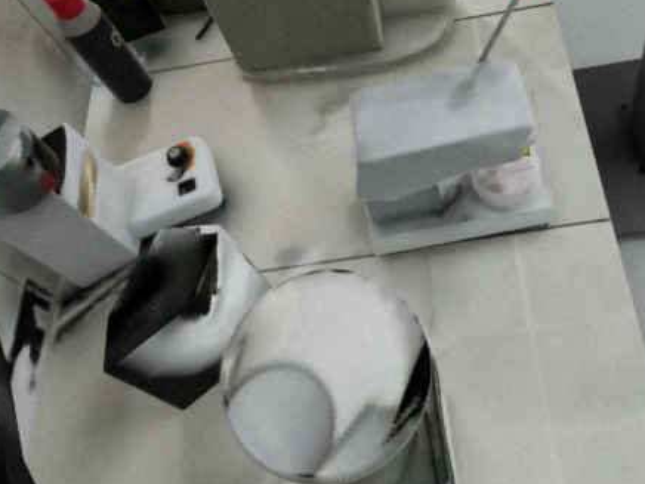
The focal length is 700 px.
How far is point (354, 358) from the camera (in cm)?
49.8
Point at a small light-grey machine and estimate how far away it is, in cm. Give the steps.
Position in the image: (406, 144)
Edges: (349, 120), (529, 107)
Size in pixels = √((529 - 349)² + (120 - 107)²) = 180 px
Real size ≈ 15.2 cm
Distance = focal length · real size / size in pixels = 700 · 15.2 / 180 = 59.1 cm
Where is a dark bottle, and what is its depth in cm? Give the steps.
Position in the image: (98, 39)
Edges: (79, 56), (113, 26)
Size in pixels = √((113 - 79)² + (56 - 26)²) = 45 px
Real size ≈ 5.3 cm
Distance = focal length · real size / size in pixels = 700 · 5.3 / 45 = 82.4 cm
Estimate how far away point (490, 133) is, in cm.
57.2
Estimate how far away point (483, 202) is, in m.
0.711
